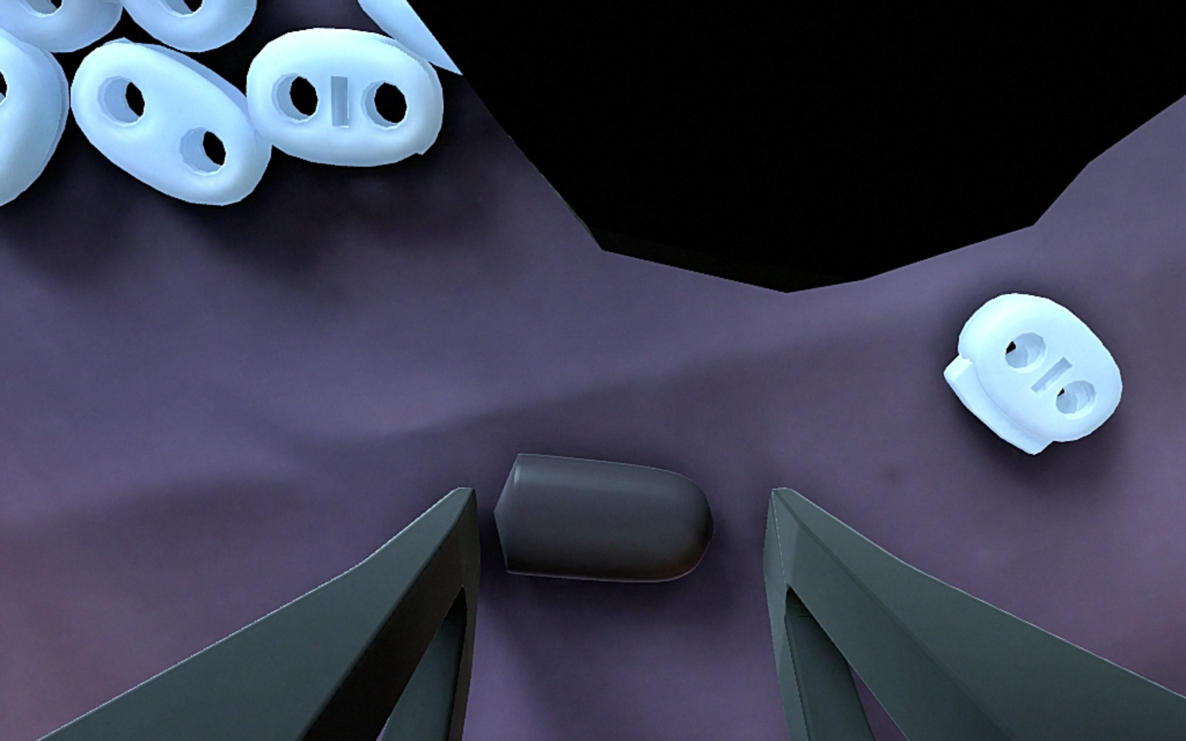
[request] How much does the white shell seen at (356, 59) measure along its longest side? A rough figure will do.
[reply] Approx. 0.02 meters.
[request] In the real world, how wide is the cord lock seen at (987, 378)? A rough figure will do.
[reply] Approx. 0.02 meters.
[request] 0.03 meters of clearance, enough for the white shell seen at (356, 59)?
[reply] Yes.
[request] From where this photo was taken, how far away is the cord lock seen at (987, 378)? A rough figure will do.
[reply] Approx. 0.12 meters.
